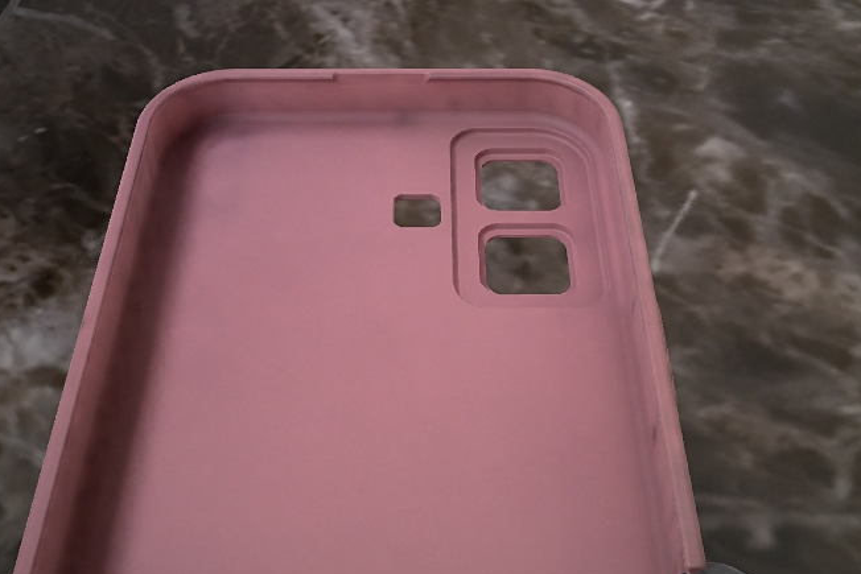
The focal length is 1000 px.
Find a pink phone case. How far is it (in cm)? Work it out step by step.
Pixel: (399, 503)
Opposite edges: (56, 414), (678, 414)
Size in the image = 678 − 56 = 622 px
Actual size ≈ 7.4 cm
Depth = focal length × actual size / size in the image = 1000 × 7.4 / 622 = 11.9 cm
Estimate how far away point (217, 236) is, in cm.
14.9
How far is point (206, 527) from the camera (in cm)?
12.0
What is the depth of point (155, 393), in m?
0.132
